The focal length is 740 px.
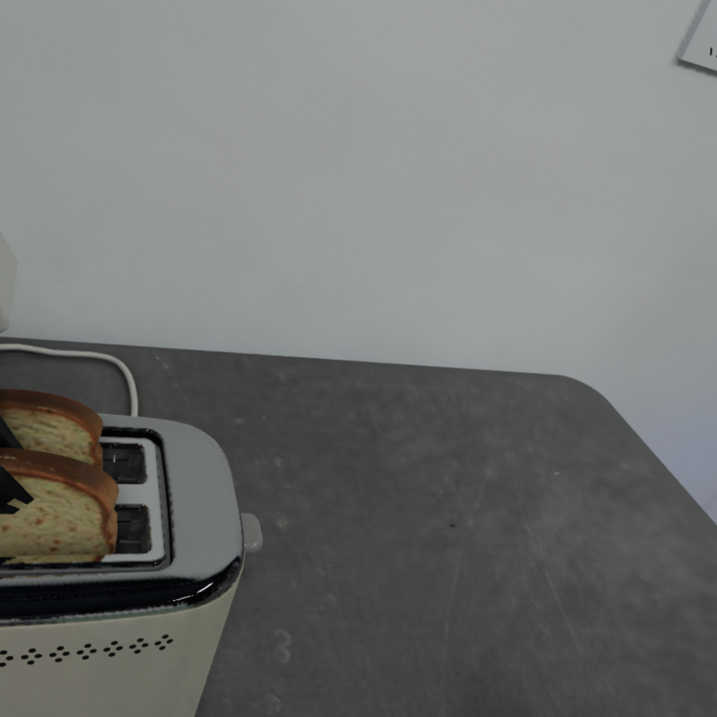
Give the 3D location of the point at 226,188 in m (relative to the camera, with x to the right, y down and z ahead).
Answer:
(-0.140, -0.181, 0.782)

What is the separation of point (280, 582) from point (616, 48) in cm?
66.9

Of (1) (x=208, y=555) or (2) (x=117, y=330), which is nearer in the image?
(1) (x=208, y=555)

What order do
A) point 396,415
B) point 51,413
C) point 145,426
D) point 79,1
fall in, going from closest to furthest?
point 51,413, point 145,426, point 79,1, point 396,415

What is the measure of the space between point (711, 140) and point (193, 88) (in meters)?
0.653

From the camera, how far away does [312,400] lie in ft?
2.881

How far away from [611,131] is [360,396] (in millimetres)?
440

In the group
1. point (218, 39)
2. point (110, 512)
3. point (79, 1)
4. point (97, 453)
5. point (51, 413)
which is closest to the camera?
point (110, 512)

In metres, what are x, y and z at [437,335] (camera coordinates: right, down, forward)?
(0.107, -0.032, 0.999)

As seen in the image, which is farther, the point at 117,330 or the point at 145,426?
the point at 117,330

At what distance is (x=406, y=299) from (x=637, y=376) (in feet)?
1.507

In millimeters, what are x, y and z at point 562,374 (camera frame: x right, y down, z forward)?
(309, 24, 1124)

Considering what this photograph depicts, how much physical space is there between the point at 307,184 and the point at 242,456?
30.1 centimetres

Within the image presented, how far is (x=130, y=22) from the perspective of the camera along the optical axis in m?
0.659

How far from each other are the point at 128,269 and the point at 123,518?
425mm

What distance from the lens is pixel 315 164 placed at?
2.612 feet

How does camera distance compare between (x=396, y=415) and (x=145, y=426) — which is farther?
(x=396, y=415)

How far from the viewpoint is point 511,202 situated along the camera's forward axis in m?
0.905

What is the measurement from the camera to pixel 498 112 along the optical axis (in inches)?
32.49

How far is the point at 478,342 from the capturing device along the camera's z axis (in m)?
1.031

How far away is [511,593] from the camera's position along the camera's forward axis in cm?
72.0

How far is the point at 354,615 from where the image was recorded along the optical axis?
643 mm

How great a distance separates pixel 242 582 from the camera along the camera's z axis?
63.6cm
